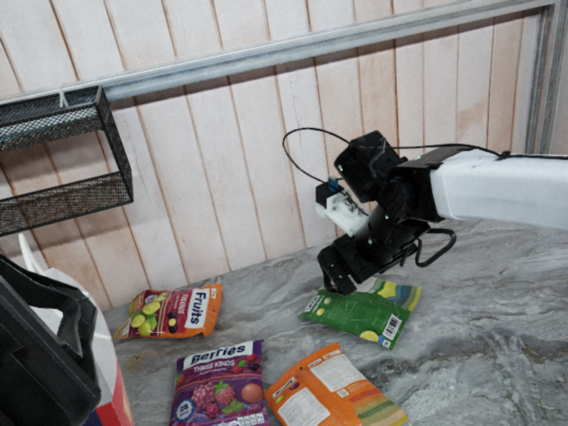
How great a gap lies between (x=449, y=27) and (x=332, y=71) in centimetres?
21.4

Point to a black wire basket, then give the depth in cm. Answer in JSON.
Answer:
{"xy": [120, 159], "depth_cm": 61.0}

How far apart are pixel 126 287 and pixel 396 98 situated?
567mm

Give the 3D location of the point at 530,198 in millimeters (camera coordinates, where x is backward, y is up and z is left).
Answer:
(-385, 12, -197)

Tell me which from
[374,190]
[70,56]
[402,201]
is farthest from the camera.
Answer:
[70,56]

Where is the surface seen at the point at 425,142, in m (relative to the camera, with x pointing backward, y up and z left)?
(-0.888, 0.130, -0.261)

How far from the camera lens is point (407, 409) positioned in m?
0.58

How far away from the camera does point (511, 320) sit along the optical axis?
2.231 feet

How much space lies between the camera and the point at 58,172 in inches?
28.29

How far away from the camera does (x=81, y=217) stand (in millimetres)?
758

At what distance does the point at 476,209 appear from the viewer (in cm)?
43.7

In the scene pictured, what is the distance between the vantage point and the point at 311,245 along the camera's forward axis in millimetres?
908

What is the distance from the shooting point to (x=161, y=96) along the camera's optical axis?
2.358 ft

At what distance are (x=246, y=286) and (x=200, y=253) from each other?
0.327 ft

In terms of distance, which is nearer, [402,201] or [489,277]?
[402,201]

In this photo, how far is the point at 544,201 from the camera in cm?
37.5

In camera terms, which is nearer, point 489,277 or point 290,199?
point 489,277

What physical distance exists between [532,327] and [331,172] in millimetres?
396
